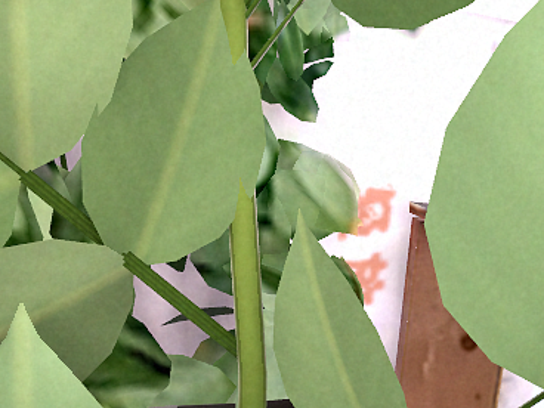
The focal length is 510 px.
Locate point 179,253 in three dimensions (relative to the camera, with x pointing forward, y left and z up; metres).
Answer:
(0.069, 0.013, -0.007)

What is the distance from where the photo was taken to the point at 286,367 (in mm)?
71

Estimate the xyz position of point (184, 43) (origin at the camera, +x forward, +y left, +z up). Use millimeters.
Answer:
(64, 11, 20)

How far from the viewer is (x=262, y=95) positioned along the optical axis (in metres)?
0.317

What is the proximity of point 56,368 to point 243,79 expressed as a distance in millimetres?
42

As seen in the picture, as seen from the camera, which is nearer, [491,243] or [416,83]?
[491,243]

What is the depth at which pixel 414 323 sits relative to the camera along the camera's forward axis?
1.183 ft

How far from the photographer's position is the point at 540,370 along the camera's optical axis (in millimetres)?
53

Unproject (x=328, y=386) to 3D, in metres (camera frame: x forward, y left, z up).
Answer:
(0.067, -0.007, -0.024)

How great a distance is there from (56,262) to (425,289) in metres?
0.330

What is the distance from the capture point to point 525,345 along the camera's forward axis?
0.172ft

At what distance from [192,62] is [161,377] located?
192 mm

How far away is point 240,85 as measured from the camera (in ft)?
0.222

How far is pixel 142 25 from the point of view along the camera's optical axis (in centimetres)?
21.9

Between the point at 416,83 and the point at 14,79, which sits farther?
the point at 416,83

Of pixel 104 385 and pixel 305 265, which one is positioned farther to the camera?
pixel 104 385

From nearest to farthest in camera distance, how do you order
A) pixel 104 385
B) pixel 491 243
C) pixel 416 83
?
pixel 491 243, pixel 104 385, pixel 416 83

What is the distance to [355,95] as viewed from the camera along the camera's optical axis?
0.353 m

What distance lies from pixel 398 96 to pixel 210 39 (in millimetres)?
309

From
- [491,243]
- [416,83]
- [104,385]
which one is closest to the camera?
[491,243]

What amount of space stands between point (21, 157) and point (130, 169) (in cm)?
1.3

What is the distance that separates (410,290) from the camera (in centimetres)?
35.8
